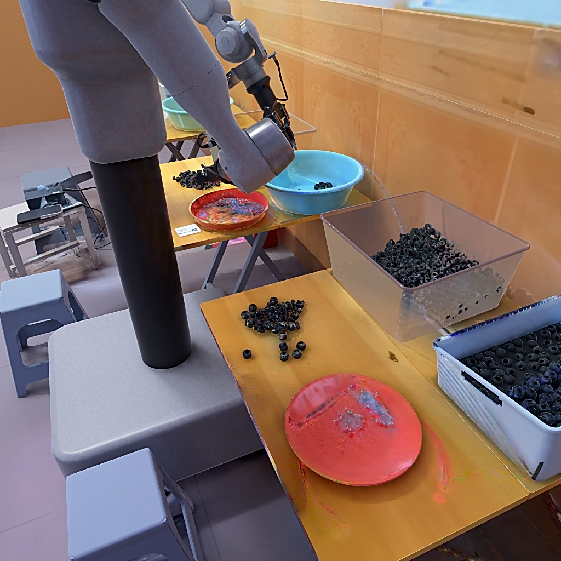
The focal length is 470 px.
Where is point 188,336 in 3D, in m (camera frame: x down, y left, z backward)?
(0.140, 0.231, -1.181)

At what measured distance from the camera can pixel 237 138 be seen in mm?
719

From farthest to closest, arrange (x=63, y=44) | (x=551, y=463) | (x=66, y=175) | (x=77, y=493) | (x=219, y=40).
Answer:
(x=66, y=175) > (x=219, y=40) > (x=77, y=493) > (x=63, y=44) > (x=551, y=463)

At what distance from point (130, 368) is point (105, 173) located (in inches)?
20.22

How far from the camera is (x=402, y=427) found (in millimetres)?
707

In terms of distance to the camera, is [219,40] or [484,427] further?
[219,40]

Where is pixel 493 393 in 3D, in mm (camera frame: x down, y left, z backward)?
(171, -322, -711)

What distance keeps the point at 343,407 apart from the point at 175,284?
0.50 metres

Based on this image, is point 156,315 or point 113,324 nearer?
point 156,315

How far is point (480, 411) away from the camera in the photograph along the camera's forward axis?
694 millimetres

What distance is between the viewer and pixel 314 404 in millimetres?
747

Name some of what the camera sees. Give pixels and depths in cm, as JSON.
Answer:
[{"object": "grey plastic stool", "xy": [136, 490], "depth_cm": 86.1}, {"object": "small metal stool", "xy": [10, 227], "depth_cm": 171.2}]

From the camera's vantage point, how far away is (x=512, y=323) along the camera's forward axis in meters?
0.79

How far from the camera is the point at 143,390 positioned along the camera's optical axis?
1109mm

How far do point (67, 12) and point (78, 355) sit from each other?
828 millimetres

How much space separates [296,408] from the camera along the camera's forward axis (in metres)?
0.73

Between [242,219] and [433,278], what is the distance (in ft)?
1.80

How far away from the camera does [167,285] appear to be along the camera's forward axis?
1.05 metres
